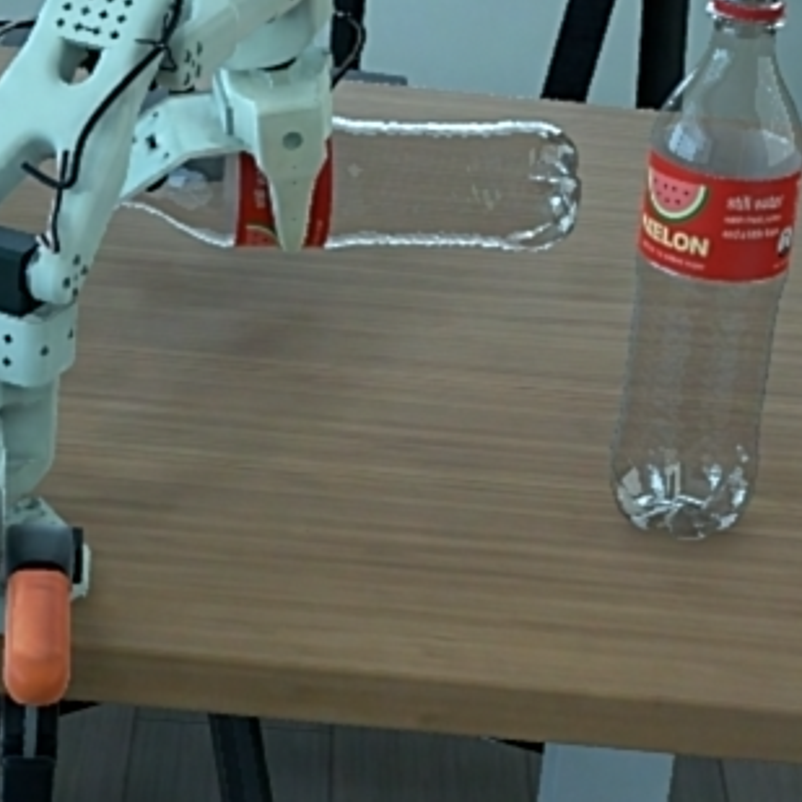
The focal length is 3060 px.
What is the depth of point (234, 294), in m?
1.509
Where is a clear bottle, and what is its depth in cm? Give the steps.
Location: (486, 164)
Opposite edges: (440, 246), (442, 125)
Size in pixels = √((442 - 440)² + (246 - 125)²) = 121 px
Physical size ≈ 5.9 cm
Depth = focal length × physical size / size in pixels = 3060 × 5.9 / 121 = 149.2 cm
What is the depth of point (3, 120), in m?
1.228
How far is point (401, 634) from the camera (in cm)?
121.2
